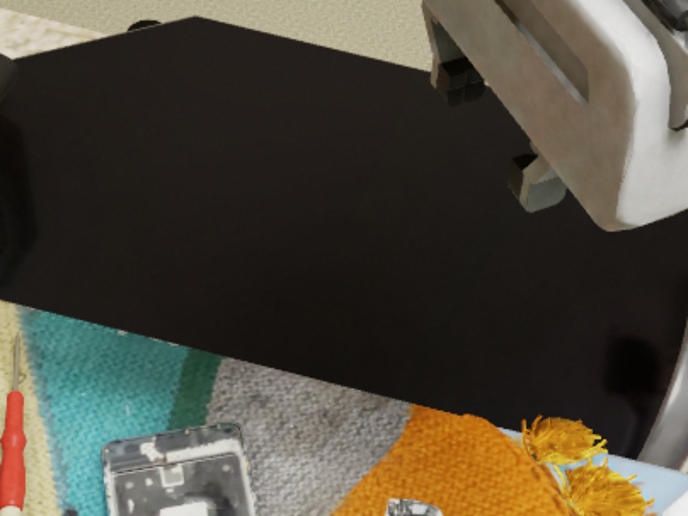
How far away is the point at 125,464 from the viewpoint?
828 mm

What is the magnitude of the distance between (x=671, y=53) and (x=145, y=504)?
42.4cm

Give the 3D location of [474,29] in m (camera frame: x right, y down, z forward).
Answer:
(0.047, -0.083, 0.579)

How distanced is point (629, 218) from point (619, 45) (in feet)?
0.206

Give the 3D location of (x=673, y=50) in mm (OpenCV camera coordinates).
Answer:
(102, -64, 489)

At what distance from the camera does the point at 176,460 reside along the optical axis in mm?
827

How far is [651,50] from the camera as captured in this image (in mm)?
495

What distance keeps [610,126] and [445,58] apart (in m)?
0.139

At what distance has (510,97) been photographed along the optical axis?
0.569 meters

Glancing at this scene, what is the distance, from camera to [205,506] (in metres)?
0.811

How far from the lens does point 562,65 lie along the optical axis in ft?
1.749

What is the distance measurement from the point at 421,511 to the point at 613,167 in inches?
13.12

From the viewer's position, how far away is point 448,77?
2.082 feet

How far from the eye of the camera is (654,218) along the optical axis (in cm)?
53.4

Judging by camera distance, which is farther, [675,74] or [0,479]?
[0,479]

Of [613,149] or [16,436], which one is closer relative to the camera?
[613,149]
